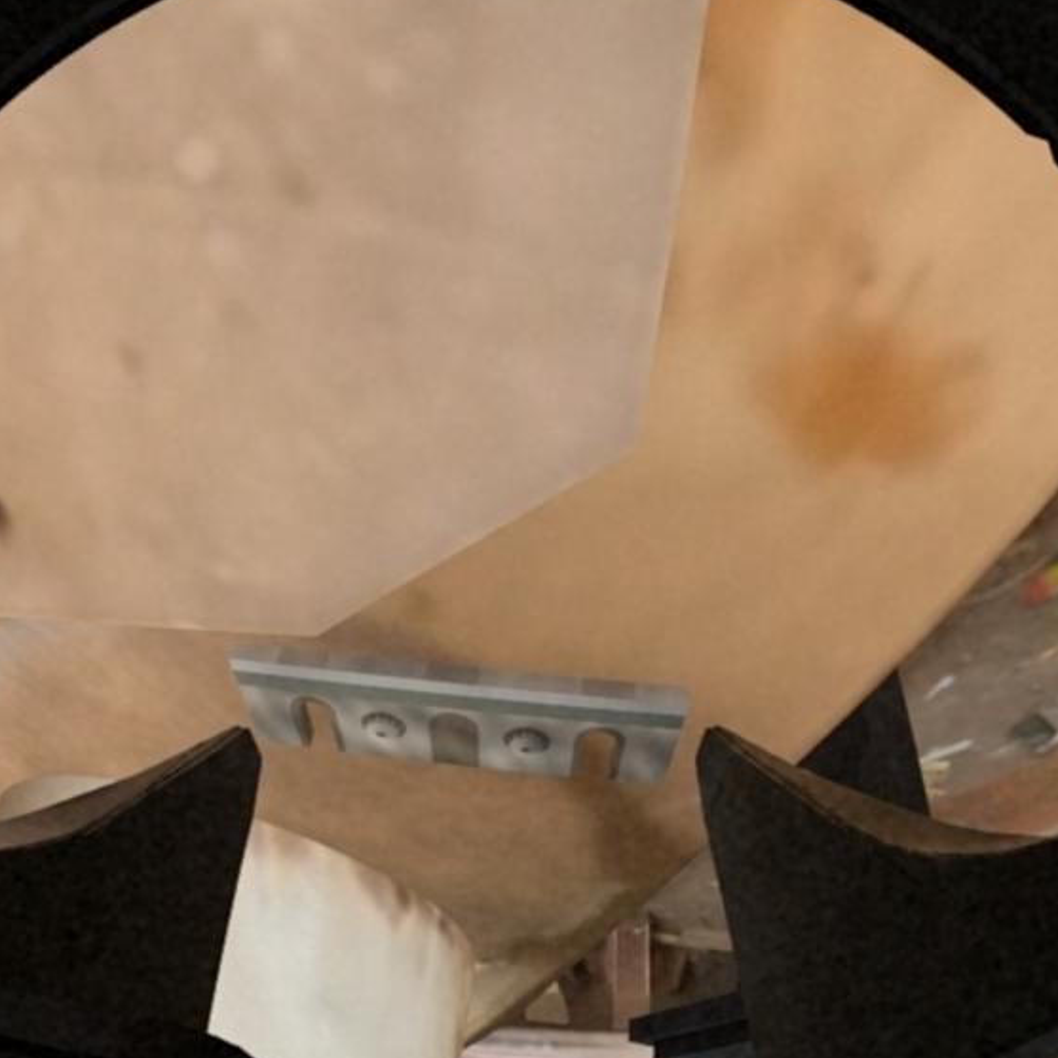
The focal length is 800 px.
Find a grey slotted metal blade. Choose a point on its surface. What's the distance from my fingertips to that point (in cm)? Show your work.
Where the fingertips would meet: pixel (473, 722), depth ≈ 14.6 cm
Grey slotted metal blade: pixel (532, 703), depth ≈ 14.3 cm
Ahead = object depth - fingertip depth = 14.3 - 14.6 = -0.3 cm
Right of the fingertips ≈ 1.1 cm
Down from the fingertips ≈ -0.4 cm
Distance = √(ahead² + right² + down²) = √((-0.3)² + 1.1² + (-0.4)²) = 1.2 cm
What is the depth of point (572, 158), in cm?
4.7
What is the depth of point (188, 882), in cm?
11.4
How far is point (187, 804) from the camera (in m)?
0.115
